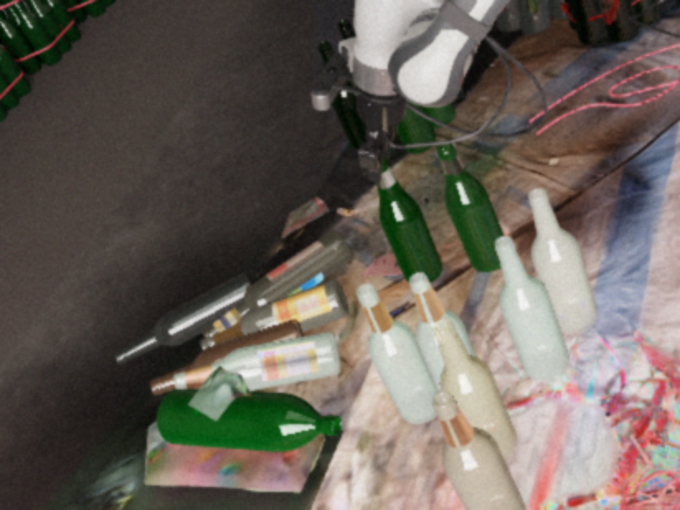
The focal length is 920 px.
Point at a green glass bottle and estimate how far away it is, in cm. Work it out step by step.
Pixel: (398, 228)
Edge pixels: (382, 230), (422, 214)
Size in the image = √((422 - 382)² + (230 - 214)²) = 43 px
Actual size ≈ 7.1 cm
Distance = focal length × actual size / size in the image = 920 × 7.1 / 43 = 151.9 cm
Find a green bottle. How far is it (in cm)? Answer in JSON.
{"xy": [228, 416], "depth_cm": 138.5}
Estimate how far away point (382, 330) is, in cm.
129.4
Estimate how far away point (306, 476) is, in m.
1.382
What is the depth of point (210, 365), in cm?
148.2
